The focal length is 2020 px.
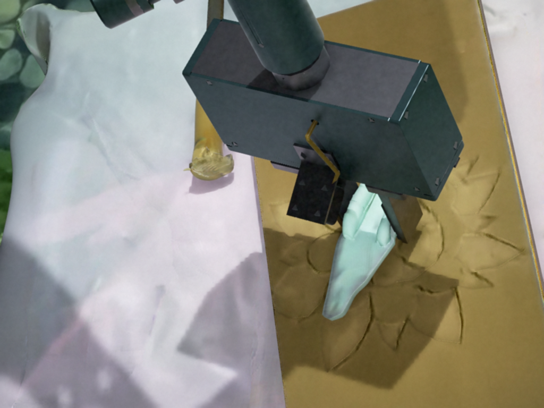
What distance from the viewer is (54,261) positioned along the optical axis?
4.702ft

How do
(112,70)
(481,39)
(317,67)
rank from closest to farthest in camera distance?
(317,67) < (481,39) < (112,70)

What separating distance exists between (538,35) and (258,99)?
28.6 centimetres

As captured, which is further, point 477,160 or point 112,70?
point 112,70

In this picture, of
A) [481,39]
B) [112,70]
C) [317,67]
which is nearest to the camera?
[317,67]

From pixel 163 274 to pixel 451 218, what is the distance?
21.1 cm

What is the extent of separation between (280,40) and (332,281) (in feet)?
0.72

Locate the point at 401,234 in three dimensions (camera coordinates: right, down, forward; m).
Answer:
(0.083, 0.020, 1.292)

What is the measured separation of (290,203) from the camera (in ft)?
4.06

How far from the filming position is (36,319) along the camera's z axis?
141.0 centimetres

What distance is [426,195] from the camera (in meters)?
1.20

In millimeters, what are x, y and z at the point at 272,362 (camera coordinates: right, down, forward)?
(1, 104, 1325)

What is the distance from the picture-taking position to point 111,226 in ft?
4.70

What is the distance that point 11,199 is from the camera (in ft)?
4.91

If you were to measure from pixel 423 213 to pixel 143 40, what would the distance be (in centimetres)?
30.7

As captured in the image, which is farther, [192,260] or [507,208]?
[192,260]

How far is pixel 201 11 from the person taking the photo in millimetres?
1520

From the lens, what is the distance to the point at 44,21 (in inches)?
62.16

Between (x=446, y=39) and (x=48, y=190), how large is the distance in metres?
0.31

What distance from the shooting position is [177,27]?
4.984 ft

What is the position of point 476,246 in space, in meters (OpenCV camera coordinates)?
(0.131, 0.027, 1.299)

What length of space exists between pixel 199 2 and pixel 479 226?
33.4 cm
